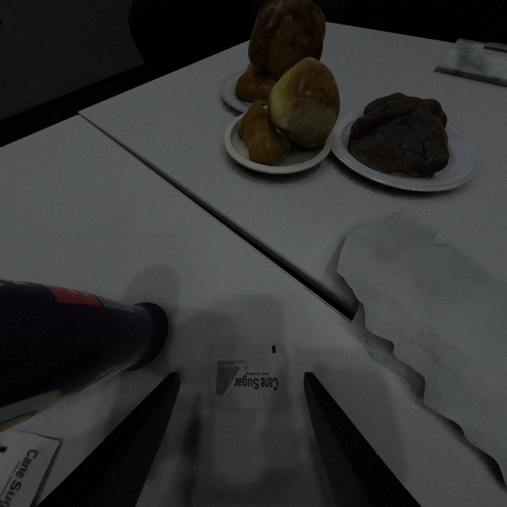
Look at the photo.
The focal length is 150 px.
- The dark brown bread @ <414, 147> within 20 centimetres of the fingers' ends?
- No
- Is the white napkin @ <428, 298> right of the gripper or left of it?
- Pretty sure it's right.
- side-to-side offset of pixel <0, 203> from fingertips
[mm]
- 306 millimetres left.
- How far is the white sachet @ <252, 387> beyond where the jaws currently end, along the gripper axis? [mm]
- Roughly 14 millimetres ahead of the tips.
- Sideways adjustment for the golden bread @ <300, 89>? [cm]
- Roughly 5.1 centimetres right.
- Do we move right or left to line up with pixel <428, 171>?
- Right, as far as I can tell.
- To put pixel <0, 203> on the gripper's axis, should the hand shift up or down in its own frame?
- Shift up.
